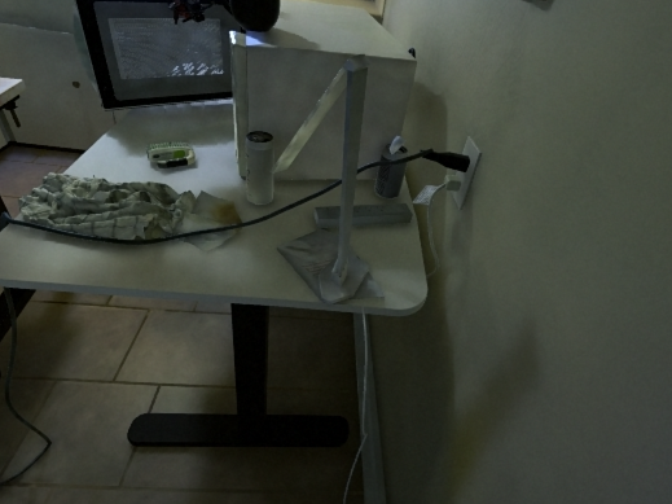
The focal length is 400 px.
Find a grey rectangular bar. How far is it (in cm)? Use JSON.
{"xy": [402, 214], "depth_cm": 90.0}
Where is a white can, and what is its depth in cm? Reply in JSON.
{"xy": [259, 148], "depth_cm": 80.5}
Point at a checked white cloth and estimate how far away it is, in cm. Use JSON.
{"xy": [80, 210], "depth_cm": 74.9}
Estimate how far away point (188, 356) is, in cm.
141.7
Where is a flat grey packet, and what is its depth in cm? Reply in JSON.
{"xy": [310, 254], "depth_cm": 79.0}
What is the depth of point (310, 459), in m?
1.212
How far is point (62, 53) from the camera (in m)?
1.904
